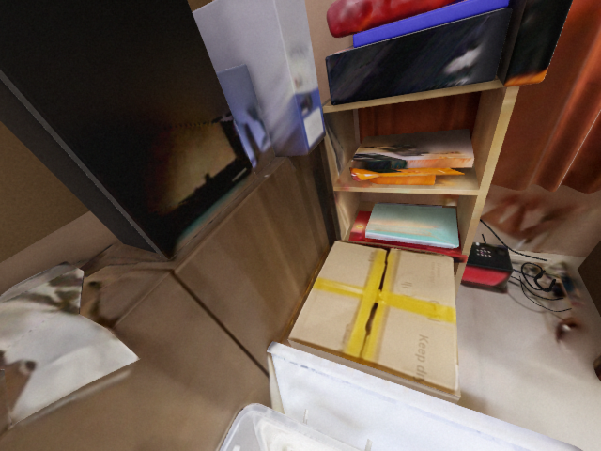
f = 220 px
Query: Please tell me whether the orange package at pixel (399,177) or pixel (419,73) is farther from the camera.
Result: the orange package at pixel (399,177)
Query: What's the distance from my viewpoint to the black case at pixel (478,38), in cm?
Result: approx. 39.5 cm
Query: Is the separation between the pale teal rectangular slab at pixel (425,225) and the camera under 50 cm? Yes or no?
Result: no
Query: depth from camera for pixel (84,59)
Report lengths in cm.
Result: approx. 23.3 cm
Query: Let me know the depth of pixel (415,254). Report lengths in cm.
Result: approx. 69.7 cm
